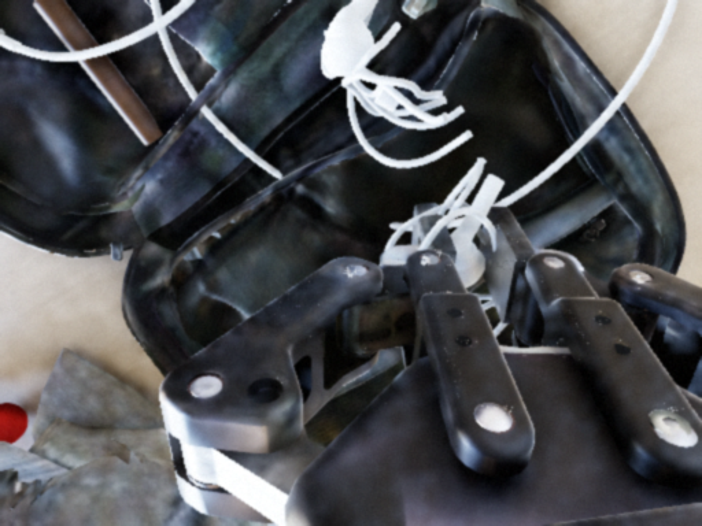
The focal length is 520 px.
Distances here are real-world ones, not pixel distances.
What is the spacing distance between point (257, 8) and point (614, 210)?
15.8 cm

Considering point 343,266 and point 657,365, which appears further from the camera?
point 343,266

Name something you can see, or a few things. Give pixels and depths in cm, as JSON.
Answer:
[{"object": "white charging cable", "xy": [140, 34], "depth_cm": 17.8}, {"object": "slim brown stick", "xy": [132, 117], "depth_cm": 20.3}, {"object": "white tangled strands", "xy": [350, 39], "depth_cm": 13.5}]

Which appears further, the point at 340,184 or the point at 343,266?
the point at 340,184

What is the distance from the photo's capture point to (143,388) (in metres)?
0.294

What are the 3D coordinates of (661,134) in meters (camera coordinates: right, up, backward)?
(0.128, 0.053, -0.215)

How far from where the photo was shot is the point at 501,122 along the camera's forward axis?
0.194 metres

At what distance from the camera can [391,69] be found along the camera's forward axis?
0.627 feet

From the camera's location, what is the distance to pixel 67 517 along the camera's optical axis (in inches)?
8.19

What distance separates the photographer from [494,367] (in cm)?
8.5

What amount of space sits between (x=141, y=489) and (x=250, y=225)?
0.127 meters

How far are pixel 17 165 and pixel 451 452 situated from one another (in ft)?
0.735

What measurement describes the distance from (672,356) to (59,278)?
0.855 feet

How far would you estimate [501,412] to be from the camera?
0.076m

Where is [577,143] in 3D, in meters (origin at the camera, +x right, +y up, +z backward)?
(0.080, 0.042, -0.184)

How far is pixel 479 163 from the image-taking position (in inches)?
5.87

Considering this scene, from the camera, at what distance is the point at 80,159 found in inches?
8.45

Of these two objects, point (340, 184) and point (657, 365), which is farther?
point (340, 184)
